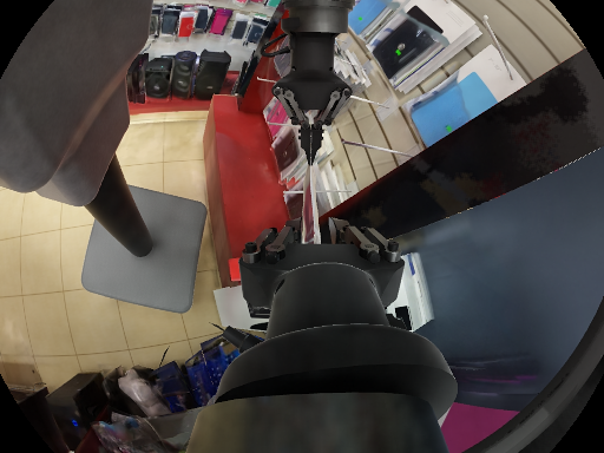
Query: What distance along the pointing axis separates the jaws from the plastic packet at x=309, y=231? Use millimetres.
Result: 21 millimeters.
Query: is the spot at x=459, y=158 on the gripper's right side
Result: Yes.
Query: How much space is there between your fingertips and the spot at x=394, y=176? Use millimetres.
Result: 239 millimeters.
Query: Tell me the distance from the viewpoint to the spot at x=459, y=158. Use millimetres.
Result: 280 millimeters.
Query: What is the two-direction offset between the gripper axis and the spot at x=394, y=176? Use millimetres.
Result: Right: 152 millimeters, then up: 31 millimeters.
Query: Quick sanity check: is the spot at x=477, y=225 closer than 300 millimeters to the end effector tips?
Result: No.
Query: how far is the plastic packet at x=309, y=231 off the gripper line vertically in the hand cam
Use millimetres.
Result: Down: 20 millimeters.
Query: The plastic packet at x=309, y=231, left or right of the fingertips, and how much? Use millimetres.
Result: Left: 6 millimeters.
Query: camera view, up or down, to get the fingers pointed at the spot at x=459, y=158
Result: Up.
